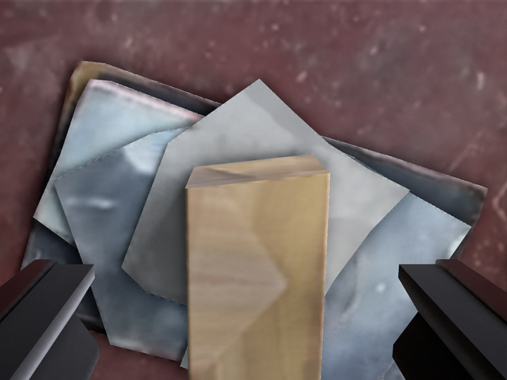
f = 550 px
gripper-frame offset to pixel (402, 156)? A rough figure will do. Spell it out.

right two inches / up one inch / forward two inches

Q: in the gripper frame, how should the end effector translate to align with pixel (353, 165)? A rough figure will do. Spell it out.

right one inch / up one inch

How far must you still advance to be level with pixel (206, 93)? A rough figure will do. Spell it out.

two inches

i need the depth for pixel (353, 165)
A rough figure will do. Spell it out.

six inches

